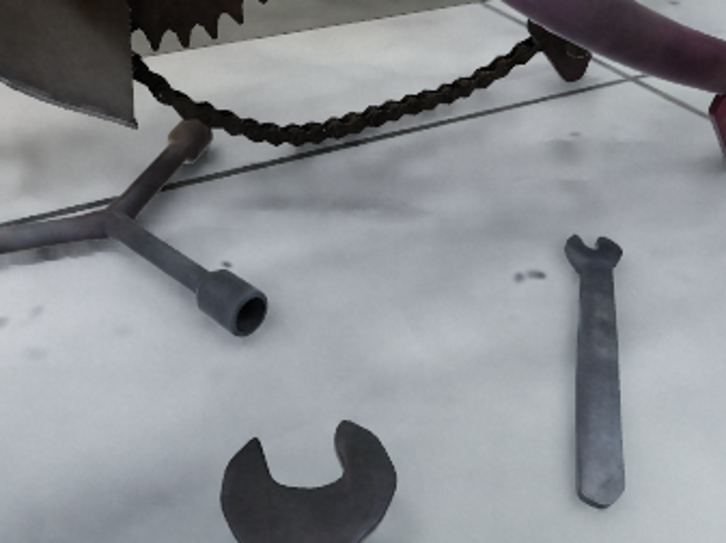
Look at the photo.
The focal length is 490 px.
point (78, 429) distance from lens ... 0.142 metres
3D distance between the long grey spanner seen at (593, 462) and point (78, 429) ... 0.161 metres
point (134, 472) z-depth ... 0.131 metres
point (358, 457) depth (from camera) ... 0.094 metres
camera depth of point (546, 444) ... 0.151 metres
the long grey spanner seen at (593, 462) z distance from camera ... 0.143 metres
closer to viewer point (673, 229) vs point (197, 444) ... Point (197, 444)
